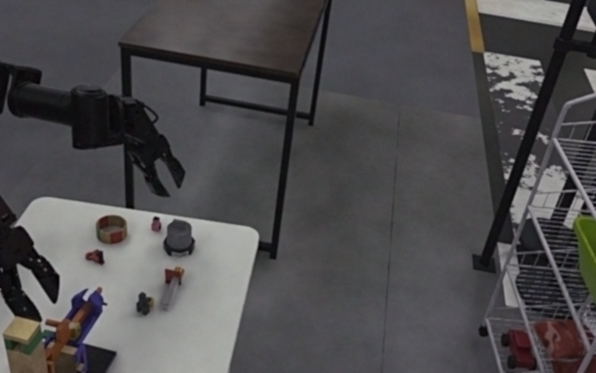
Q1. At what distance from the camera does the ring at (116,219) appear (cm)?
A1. About 174 centimetres

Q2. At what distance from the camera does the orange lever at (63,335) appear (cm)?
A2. About 129 centimetres

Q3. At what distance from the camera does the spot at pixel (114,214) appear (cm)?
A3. About 174 centimetres

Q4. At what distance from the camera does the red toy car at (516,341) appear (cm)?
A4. About 239 centimetres

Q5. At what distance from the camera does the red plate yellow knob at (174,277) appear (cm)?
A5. About 158 centimetres

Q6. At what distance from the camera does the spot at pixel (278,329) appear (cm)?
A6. About 259 centimetres

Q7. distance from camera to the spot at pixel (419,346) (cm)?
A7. About 261 centimetres

